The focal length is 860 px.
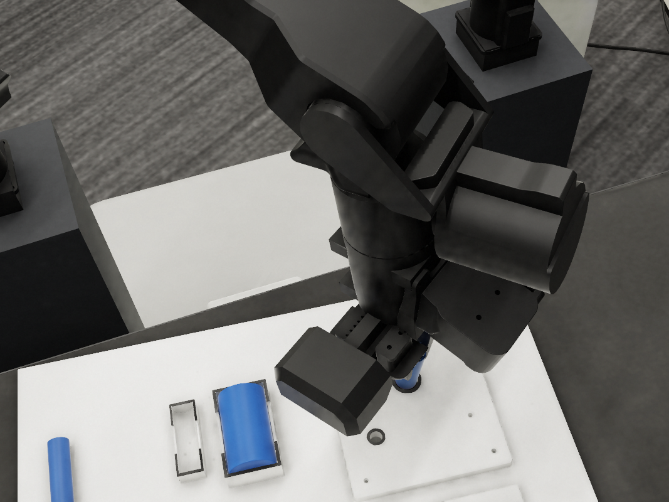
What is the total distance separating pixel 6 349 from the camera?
2.725 ft

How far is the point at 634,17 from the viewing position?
77.30 inches

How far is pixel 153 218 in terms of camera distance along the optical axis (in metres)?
1.40

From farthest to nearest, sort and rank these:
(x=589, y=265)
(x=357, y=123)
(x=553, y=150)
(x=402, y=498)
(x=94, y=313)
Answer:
1. (x=553, y=150)
2. (x=94, y=313)
3. (x=589, y=265)
4. (x=402, y=498)
5. (x=357, y=123)

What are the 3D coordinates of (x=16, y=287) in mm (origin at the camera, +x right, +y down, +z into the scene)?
(-281, 32, 766)

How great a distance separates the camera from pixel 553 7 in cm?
145.2

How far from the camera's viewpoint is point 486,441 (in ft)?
1.94

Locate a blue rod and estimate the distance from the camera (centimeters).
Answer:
(60, 464), 59.0 centimeters

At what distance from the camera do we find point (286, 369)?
0.49 metres

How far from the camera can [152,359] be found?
65.0 cm

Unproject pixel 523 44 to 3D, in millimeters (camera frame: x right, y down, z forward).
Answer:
(182, -197, 816)

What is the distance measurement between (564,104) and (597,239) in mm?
199

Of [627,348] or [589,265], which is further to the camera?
[589,265]

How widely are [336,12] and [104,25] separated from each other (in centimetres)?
177.7

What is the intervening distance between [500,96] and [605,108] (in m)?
1.09

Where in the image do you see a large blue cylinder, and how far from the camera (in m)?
(249, 447), 0.571 m

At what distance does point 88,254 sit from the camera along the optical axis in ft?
2.52

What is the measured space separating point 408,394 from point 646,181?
298mm

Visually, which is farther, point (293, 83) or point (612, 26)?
point (612, 26)
